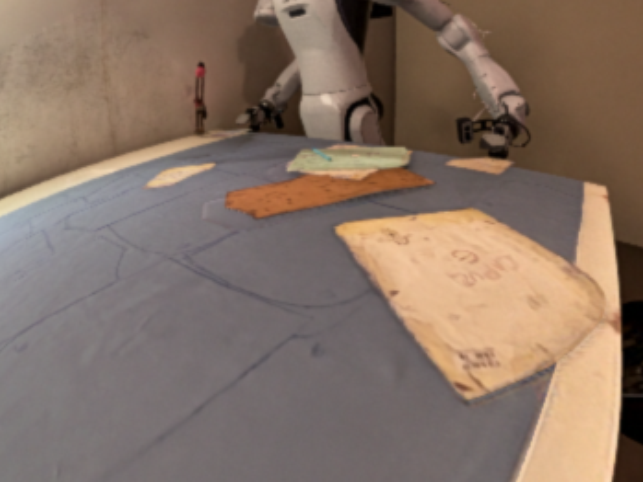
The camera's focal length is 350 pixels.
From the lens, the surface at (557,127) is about 185.0 cm away.
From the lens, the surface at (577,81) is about 163.3 cm away.
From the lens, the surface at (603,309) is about 25.1 cm away.
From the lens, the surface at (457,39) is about 86.7 cm away.
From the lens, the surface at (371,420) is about 20.3 cm away.
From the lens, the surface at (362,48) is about 98.5 cm away.
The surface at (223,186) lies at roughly 65.5 cm from the camera.
